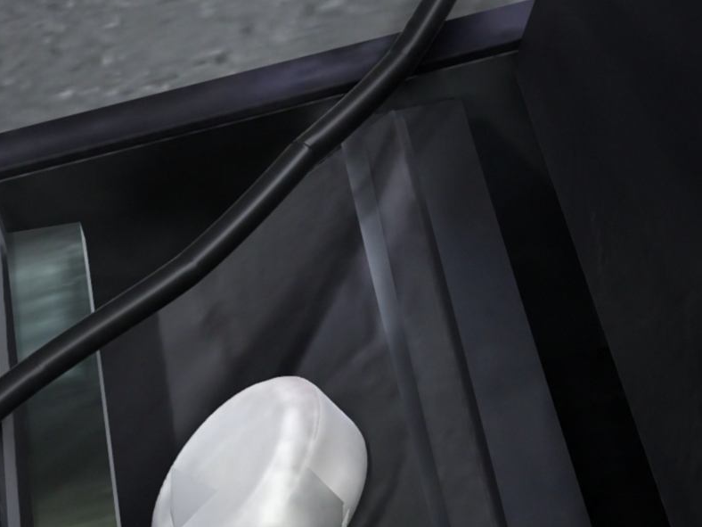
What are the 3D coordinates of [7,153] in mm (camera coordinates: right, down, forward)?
(-65, -21, 695)

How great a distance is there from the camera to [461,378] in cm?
61.0

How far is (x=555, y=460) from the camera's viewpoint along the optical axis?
0.590 m

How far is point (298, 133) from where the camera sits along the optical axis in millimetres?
693

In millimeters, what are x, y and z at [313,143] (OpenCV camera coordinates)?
(-7, -22, 659)

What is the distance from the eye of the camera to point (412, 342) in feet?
2.053

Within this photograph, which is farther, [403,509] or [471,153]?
[471,153]

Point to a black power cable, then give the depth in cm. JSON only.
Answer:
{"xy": [306, 158], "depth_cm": 65.7}

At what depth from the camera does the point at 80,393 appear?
0.639m

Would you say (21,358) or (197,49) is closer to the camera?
(21,358)

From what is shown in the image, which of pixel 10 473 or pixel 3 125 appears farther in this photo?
pixel 3 125

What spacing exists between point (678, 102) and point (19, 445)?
0.132 meters

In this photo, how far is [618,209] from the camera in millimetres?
618

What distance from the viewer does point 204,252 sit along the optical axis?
25.15 inches

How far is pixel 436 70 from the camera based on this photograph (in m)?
0.690

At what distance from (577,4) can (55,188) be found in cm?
10.7

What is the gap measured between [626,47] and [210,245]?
8.0cm

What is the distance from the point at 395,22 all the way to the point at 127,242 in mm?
67
